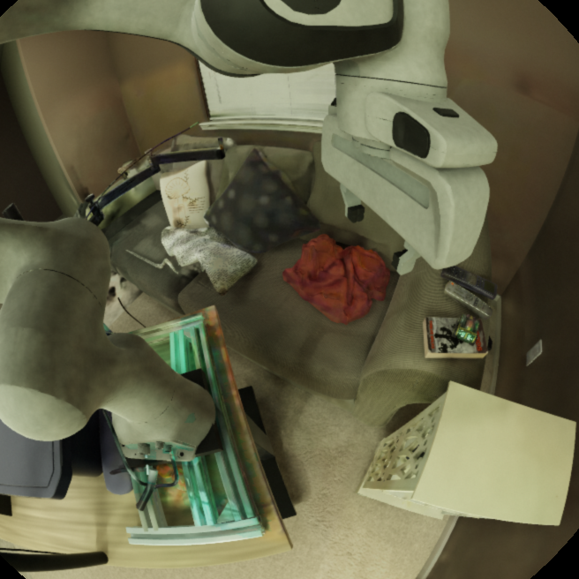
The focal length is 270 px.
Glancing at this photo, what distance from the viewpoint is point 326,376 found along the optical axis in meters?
0.874

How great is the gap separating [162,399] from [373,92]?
1.286 feet

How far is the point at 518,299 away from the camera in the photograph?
3.651 feet

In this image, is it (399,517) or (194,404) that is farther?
(399,517)

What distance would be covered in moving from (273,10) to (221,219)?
1.297m

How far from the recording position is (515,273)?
1247 millimetres

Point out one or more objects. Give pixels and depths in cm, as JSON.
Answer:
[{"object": "dark polka dot pillow", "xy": [259, 224], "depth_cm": 122.4}, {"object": "orange red blanket", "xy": [327, 280], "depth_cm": 100.1}, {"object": "dark grey remote control", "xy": [478, 286], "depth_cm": 66.3}, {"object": "side table", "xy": [501, 481], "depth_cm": 30.8}, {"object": "small green car", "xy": [469, 337], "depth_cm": 53.2}]

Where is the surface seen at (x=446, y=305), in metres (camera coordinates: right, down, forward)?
(0.452, 0.048, 0.677)

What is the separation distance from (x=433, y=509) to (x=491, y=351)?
0.941 metres

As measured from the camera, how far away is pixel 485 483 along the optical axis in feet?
1.044

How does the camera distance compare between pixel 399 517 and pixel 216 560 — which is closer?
pixel 216 560

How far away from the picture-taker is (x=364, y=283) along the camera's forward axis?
102.4 cm

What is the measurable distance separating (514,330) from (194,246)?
167.8 cm

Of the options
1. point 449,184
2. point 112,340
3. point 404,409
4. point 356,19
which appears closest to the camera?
point 356,19

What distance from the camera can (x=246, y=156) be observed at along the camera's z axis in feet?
4.024

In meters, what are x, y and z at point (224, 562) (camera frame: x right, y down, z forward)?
(-0.109, 0.496, 0.289)

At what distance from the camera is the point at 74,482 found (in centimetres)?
36.2

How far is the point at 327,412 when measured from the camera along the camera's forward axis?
3.764 ft
